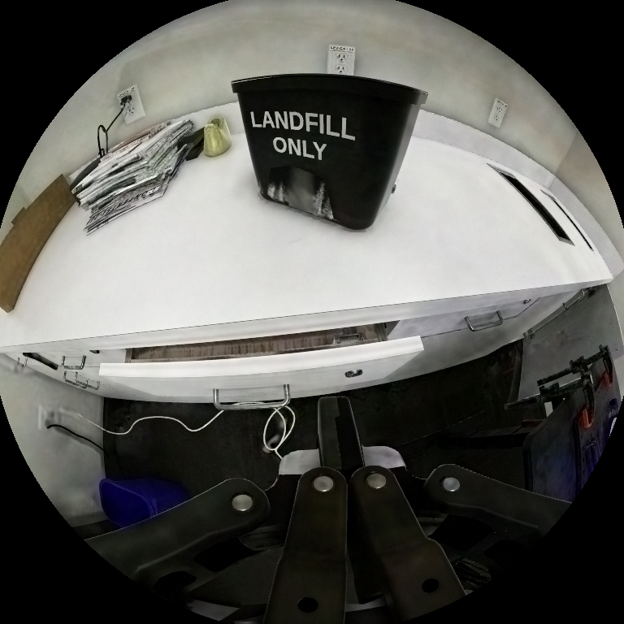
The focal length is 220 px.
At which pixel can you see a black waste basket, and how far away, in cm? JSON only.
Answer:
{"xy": [344, 127], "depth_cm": 13.6}

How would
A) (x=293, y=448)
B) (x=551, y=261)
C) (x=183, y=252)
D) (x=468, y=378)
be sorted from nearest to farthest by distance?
(x=183, y=252)
(x=551, y=261)
(x=293, y=448)
(x=468, y=378)

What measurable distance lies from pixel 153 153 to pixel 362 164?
39.2 cm

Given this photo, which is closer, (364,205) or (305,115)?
(305,115)

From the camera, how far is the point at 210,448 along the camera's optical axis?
808 millimetres

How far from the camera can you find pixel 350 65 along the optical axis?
0.318 m

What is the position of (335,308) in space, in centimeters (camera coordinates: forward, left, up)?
(19.0, -2.1, 0.3)

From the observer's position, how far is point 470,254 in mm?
231

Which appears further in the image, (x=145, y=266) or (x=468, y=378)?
(x=468, y=378)

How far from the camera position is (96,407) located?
69.1cm

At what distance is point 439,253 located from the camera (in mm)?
228

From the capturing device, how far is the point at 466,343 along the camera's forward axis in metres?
0.523

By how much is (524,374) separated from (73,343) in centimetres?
170.3

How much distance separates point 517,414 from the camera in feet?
2.731

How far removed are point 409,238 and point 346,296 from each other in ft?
0.396

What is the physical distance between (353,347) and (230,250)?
0.549ft

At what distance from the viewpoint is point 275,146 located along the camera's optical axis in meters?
0.182

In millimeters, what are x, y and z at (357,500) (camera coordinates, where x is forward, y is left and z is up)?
(36, -10, -42)
